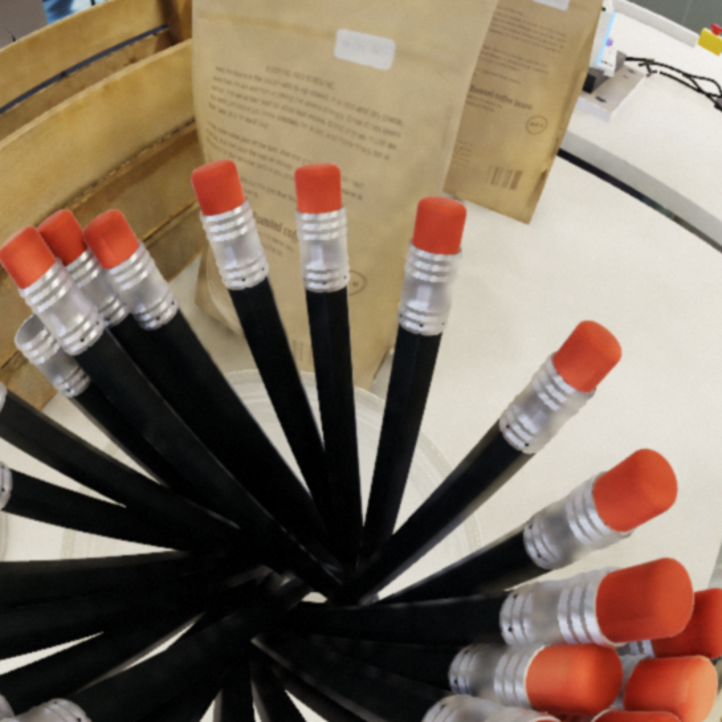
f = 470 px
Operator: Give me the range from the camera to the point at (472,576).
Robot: approx. 6 centimeters
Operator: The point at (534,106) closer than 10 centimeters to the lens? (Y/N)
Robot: N
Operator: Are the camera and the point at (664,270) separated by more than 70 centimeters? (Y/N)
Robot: N
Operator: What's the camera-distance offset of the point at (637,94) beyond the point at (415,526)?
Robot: approx. 43 centimeters
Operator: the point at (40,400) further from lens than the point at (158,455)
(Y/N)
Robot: Y
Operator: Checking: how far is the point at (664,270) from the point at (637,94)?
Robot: approx. 39 centimeters
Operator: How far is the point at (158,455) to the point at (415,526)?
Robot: approx. 5 centimeters
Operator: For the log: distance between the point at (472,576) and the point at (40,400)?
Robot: approx. 26 centimeters
